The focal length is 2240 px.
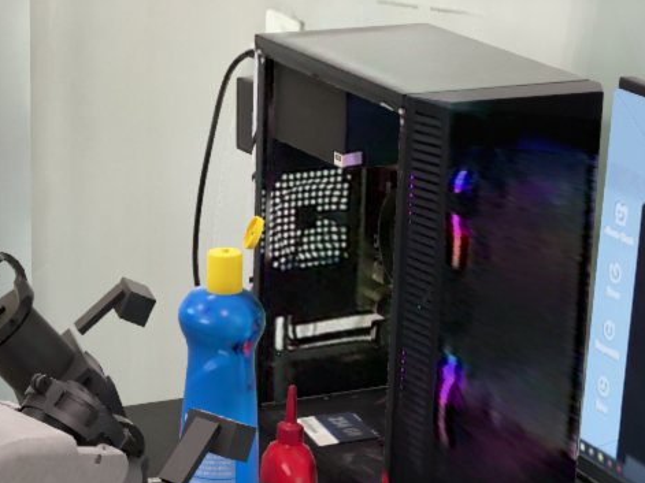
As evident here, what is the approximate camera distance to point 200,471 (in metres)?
1.70

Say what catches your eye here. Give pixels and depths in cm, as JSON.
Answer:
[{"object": "blue cleaner bottle", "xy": [218, 370], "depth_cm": 167.6}]

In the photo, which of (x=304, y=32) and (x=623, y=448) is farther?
(x=304, y=32)

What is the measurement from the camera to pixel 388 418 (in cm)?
177.5

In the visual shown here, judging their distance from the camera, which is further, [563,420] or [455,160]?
[563,420]

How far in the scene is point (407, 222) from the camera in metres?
1.72

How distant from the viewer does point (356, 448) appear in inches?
75.84

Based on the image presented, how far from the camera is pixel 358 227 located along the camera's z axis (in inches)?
79.87

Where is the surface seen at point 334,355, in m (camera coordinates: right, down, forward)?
(0.011, 0.104, 2.052)

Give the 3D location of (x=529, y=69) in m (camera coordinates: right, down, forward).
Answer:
(0.167, -0.140, 1.811)

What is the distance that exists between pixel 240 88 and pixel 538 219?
74.4cm

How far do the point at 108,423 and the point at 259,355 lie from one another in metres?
0.66

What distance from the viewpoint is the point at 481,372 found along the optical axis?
5.771ft

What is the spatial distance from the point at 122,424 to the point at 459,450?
0.46 m

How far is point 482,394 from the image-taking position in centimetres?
176.5

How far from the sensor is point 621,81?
63.67 inches

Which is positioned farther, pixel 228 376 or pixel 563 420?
pixel 563 420
